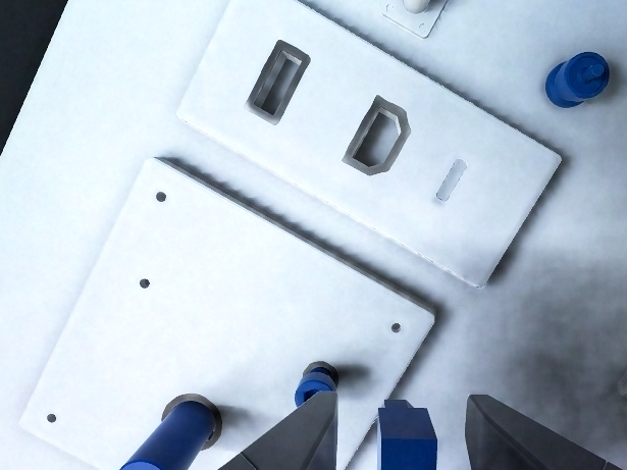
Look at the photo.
**Question:** Depth-wise, which is further back, the blue rectangular block at x=400, y=440 or the small blue connector at x=594, y=77?
**Answer:** The small blue connector

**Question:** I'd like to know the width of the small blue connector at x=594, y=77.
**Answer:** Around 13 mm

**Question:** Length of the straight line joining the blue rectangular block at x=400, y=440 and the small blue connector at x=594, y=77?
**Answer:** Around 124 mm

